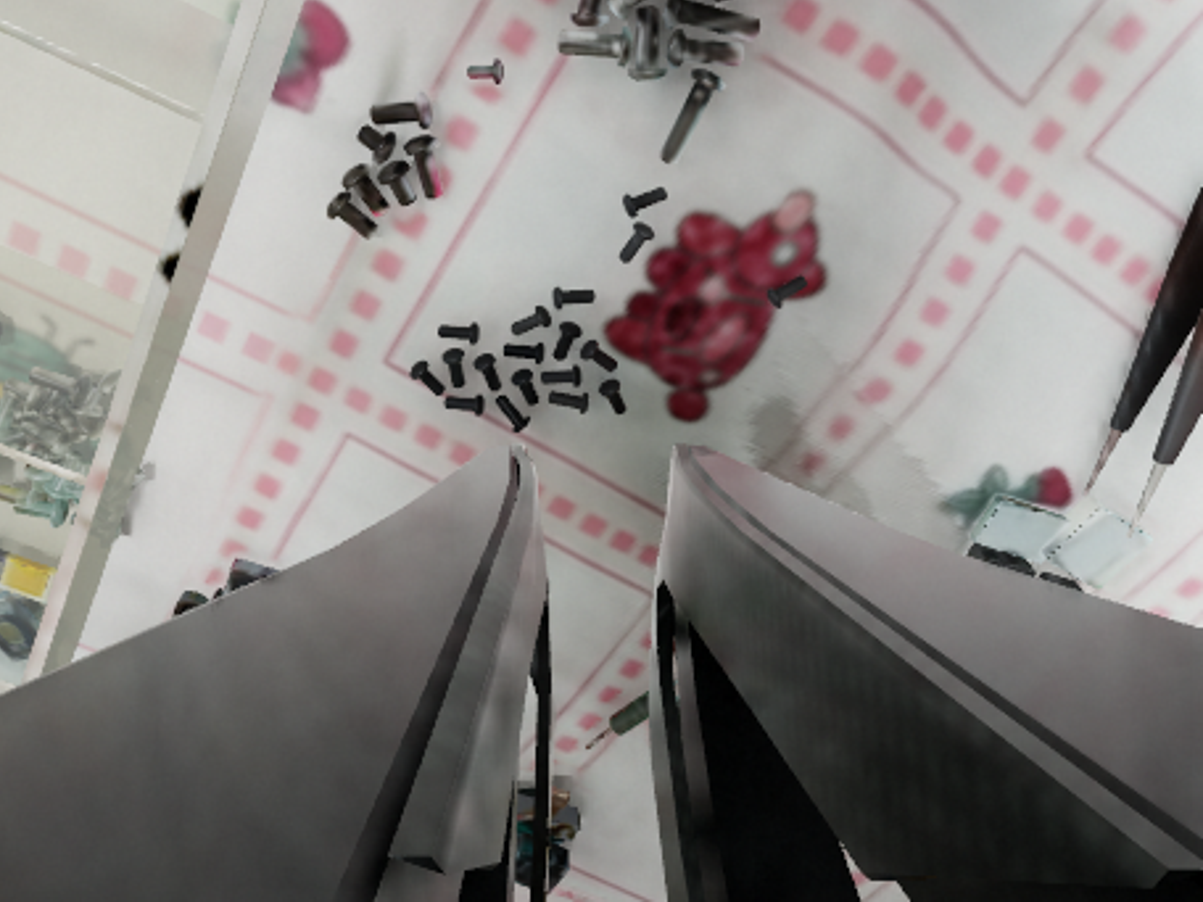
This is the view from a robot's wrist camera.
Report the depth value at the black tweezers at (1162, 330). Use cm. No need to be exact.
~14 centimetres

